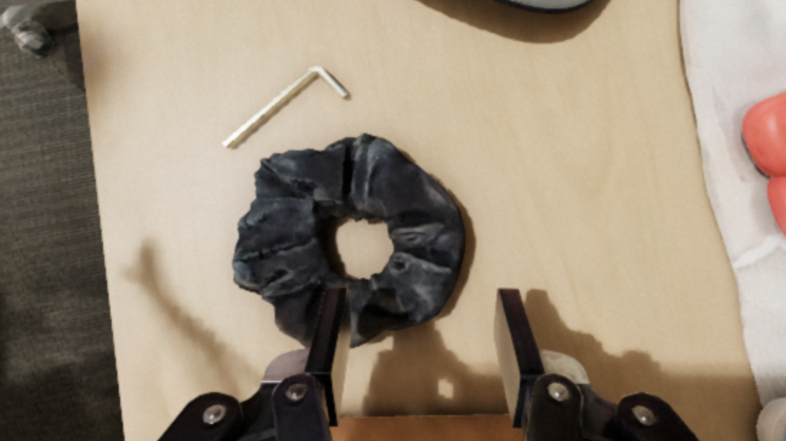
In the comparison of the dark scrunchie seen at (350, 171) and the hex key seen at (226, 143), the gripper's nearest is the dark scrunchie.
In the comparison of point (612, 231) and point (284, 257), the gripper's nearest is point (284, 257).
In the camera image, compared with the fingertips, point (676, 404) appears lower.
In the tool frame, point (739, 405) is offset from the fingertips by 5.6 inches right, 2.7 inches down and 0.4 inches forward.
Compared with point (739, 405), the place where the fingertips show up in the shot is higher.
